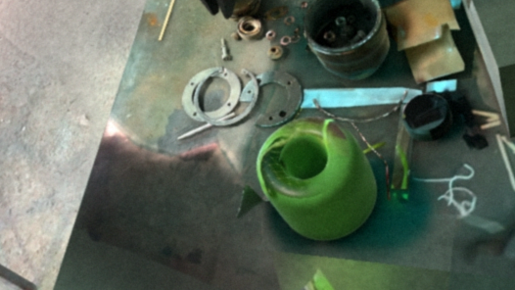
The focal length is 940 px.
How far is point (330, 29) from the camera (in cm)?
116.4
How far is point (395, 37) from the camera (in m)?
1.17
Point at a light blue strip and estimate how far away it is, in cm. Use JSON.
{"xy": [369, 94], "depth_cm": 114.2}
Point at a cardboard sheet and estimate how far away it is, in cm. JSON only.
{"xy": [429, 23], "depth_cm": 112.0}
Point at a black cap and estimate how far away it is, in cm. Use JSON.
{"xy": [426, 116], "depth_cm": 107.2}
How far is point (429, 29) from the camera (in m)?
1.11
